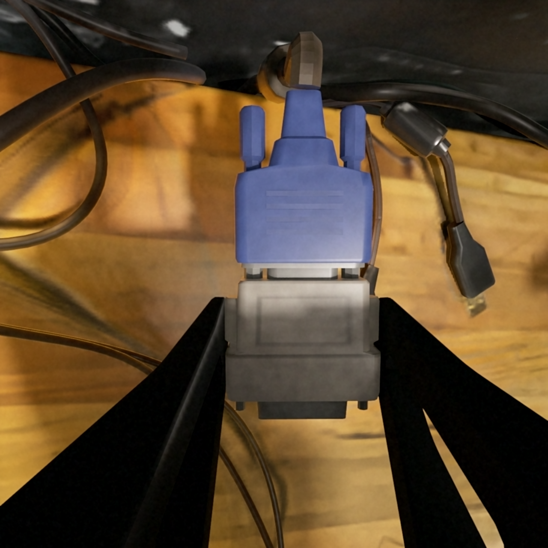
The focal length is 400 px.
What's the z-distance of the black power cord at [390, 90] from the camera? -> 6.9 inches
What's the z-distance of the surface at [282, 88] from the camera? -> 4.9 inches
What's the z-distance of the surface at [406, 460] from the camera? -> 3.4 inches
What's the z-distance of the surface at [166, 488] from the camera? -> 2.1 inches
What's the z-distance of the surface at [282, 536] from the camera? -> 6.9 inches
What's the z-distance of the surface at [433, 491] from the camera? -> 3.3 inches
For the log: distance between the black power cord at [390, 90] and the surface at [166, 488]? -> 6.9 inches
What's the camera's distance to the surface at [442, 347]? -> 3.0 inches
